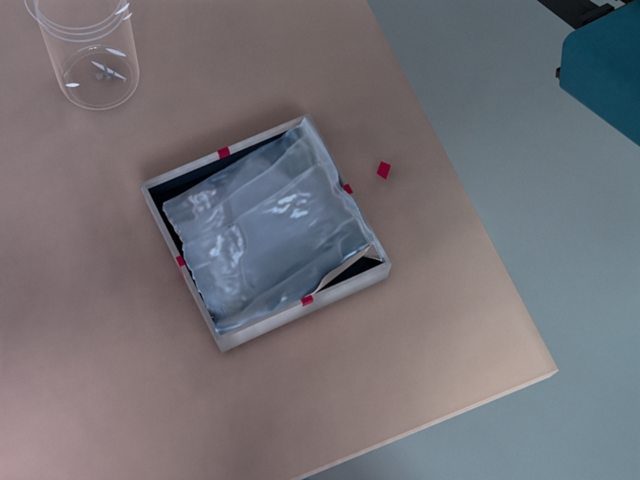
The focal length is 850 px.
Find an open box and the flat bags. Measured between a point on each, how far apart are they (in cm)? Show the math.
Open box: pixel (171, 185), depth ≈ 81.5 cm
Flat bags: pixel (314, 212), depth ≈ 80.6 cm
Gap across the image ≈ 14.0 cm
Depth gap = 81.5 - 80.6 = 0.9 cm
Distance = √(gap across the image² + depth gap²) = √(14.0² + 0.9²) = 14.0 cm
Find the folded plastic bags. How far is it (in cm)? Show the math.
Position in the image: (189, 220)
Edges: (173, 228), (321, 139)
Size in the image = √((321 - 173)² + (228 - 139)²) = 173 px
Actual size ≈ 16.6 cm
Distance from the camera = focal length × actual size / size in the image = 850 × 16.6 / 173 = 81.6 cm
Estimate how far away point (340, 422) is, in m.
0.764
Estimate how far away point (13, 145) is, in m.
0.844
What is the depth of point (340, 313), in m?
0.805
